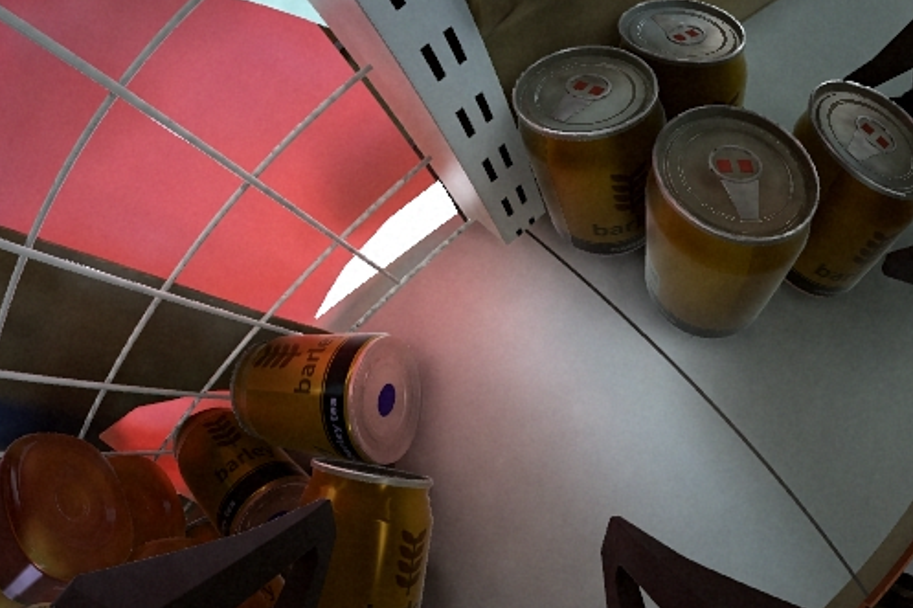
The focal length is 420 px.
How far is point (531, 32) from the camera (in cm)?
14.0
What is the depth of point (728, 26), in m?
0.127
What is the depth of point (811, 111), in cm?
10.0
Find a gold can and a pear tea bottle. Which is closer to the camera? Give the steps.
Gold can: at (329, 397), depth ≈ 17.6 cm
Pear tea bottle: at (59, 491), depth ≈ 10.6 cm
Depths: 10.6 < 17.6
Closer to the camera: pear tea bottle
